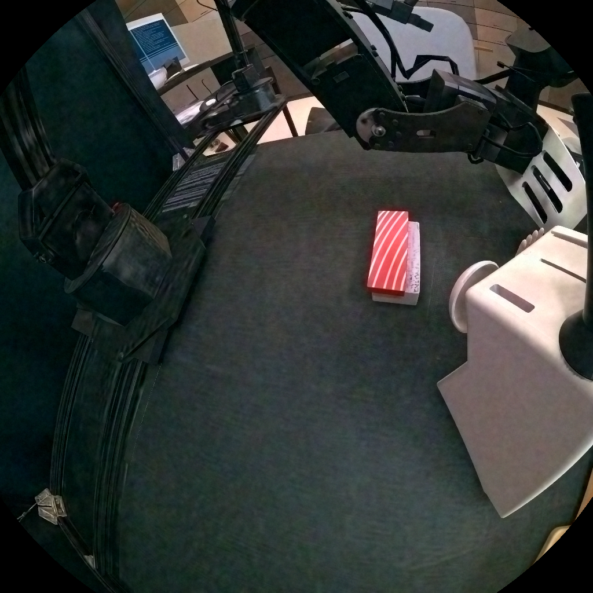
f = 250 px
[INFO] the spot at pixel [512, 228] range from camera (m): 0.171
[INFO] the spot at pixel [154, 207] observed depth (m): 0.398
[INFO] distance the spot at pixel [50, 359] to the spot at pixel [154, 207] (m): 0.343
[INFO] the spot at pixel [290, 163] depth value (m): 0.329
